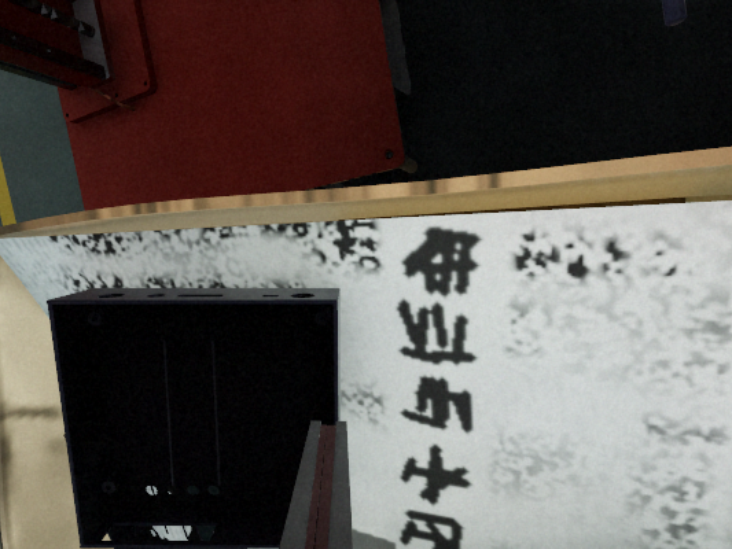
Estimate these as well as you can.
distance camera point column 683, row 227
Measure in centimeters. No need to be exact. It's about 15 cm away.
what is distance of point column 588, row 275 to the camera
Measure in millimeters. 159 mm, roughly.
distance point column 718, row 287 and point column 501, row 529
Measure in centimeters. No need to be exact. The distance is about 14 cm.
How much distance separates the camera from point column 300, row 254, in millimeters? I'd estimate 192 mm.
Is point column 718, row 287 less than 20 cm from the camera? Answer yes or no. yes
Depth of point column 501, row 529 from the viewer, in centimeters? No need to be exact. It's 20 cm away.
